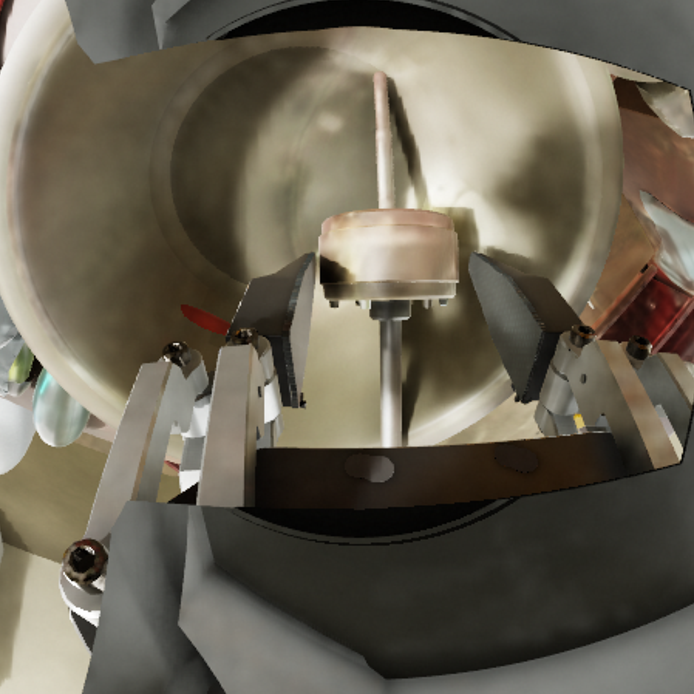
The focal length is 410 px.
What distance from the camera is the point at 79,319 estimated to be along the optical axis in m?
0.104

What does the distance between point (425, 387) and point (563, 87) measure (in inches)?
4.48

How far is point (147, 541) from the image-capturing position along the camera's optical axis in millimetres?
15

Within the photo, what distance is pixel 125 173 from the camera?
0.118 metres

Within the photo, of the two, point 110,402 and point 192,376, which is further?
point 110,402

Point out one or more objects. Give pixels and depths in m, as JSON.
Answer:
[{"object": "motor rotor", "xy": [399, 248], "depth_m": 0.111}, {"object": "red tool handle", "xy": [217, 322], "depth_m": 0.162}]

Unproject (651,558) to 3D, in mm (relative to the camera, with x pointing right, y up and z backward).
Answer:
(17, -12, -16)

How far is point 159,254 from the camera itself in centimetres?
14.6

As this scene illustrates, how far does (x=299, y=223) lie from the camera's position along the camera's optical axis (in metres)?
0.163

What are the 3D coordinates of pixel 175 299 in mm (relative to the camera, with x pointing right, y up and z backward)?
(-68, 19, -151)

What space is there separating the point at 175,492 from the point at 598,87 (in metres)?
1.303

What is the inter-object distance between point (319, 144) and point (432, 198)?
5.3cm

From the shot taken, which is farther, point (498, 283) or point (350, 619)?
point (498, 283)

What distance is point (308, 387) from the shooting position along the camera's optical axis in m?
0.164

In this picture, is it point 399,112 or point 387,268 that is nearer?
point 387,268

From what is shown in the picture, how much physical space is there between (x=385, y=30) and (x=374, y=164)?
56 millimetres

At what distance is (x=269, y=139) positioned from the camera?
139 mm

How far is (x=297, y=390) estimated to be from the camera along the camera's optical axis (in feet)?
0.294
